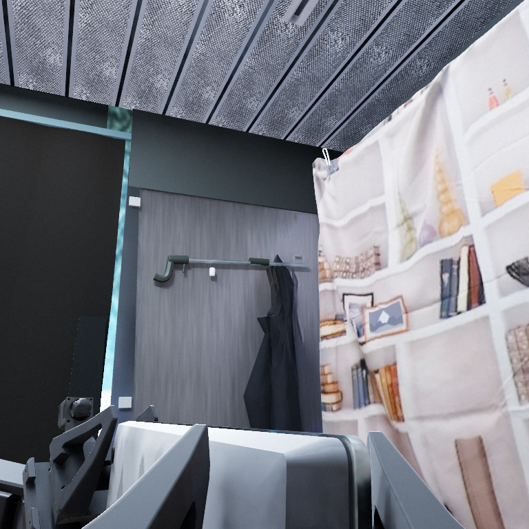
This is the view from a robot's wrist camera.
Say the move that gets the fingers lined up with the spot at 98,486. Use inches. left 7 inches and down 11 inches
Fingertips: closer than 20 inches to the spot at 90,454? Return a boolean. true
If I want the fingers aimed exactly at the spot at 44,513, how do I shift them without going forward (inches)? left 8 inches and down 10 inches
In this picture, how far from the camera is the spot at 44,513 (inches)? 15 inches
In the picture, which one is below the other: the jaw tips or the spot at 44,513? the spot at 44,513
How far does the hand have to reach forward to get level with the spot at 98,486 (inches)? 9 inches
